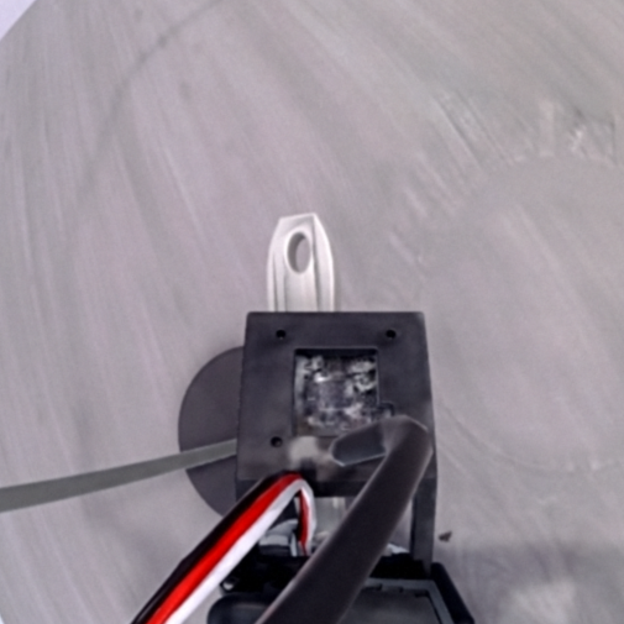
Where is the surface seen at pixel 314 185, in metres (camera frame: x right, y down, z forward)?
(0.001, -0.083, 0.279)

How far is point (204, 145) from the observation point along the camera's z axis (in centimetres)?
31.9

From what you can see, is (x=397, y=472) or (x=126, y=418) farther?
(x=126, y=418)

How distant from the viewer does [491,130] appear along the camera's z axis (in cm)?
24.1

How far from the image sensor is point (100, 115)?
1.242ft

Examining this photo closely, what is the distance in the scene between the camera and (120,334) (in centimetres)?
32.5

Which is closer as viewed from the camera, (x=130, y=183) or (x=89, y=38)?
(x=130, y=183)

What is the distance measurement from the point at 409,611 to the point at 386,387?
55 millimetres

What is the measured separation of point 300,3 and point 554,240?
0.283m

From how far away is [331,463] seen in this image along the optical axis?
9.9 cm

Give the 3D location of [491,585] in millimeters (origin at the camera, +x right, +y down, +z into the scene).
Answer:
(104, 162, 207)

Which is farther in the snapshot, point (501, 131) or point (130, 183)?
point (130, 183)

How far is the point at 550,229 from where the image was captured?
0.222 meters

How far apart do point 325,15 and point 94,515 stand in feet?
1.519

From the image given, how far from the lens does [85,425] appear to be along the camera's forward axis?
33.0 cm

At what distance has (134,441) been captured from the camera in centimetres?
30.8

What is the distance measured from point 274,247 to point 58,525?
0.371m
